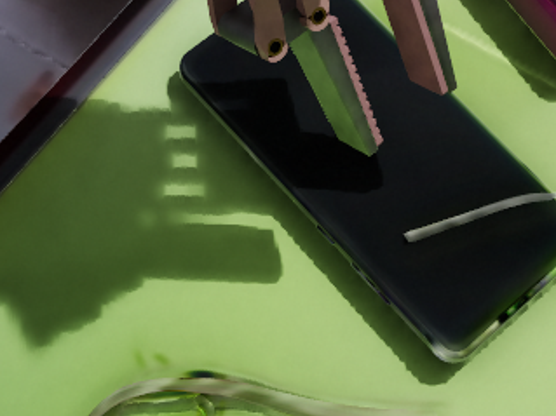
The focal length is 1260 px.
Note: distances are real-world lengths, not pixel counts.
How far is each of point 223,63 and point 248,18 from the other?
0.105m

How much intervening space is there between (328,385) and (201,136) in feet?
0.376

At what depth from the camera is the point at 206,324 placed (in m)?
0.489

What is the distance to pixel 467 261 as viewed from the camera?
486 mm

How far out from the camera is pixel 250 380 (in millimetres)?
482

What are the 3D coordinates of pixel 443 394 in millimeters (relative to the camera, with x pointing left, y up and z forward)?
(-63, -71, 484)

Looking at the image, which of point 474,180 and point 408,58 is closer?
point 408,58

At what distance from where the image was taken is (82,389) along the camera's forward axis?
1.569ft

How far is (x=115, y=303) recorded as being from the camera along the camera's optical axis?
491 mm

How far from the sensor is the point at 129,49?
0.531 metres

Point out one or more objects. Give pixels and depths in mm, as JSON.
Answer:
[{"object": "thin stalk", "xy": [487, 211], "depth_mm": 492}]

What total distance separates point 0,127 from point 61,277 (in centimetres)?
96.1

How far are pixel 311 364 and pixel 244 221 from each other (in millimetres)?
63

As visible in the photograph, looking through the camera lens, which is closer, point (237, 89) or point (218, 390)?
point (218, 390)

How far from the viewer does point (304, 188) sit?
0.496 meters

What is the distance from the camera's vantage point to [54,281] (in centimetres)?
49.3

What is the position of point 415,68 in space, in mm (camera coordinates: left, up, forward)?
(-51, 52, 465)
